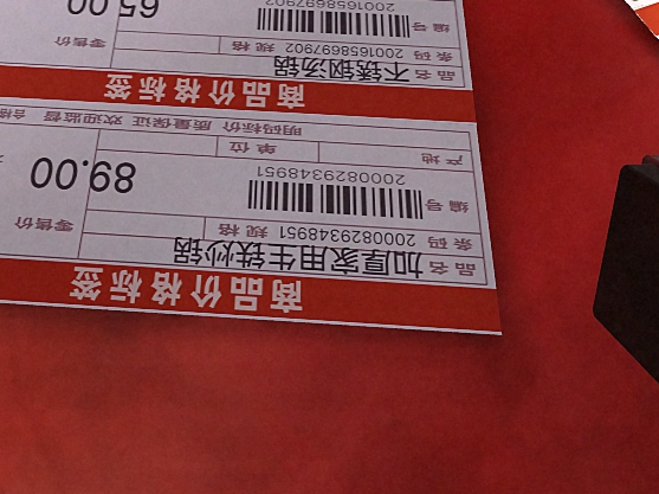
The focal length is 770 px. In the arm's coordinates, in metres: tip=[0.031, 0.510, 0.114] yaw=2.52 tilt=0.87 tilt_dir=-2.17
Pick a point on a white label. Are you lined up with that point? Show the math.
White label: at (181, 183)
Going straight down, the gripper lands at: (207, 346)
Error right in the picture ~ -0.004 m
Error up in the picture ~ 0.026 m
Picture right, in the arm's axes = (cos(yaw), sin(yaw)) = (cos(2.52), sin(2.52)) = (-0.813, 0.582)
Picture up, in the arm's axes = (-sin(yaw), cos(yaw)) = (-0.582, -0.813)
Move = error right * picture right + error up * picture up = -0.004 * (-0.813, 0.582) + 0.026 * (-0.582, -0.813) = (-0.012, -0.023) m
New position = tip + move = (0.031, 0.510) + (-0.012, -0.023) = (0.019, 0.487) m
Distance to move = sqrt((-0.012)**2 + (-0.023)**2) = 0.026 m
Lined up (within 0.02 m)? 0.026 >= 0.02, so no
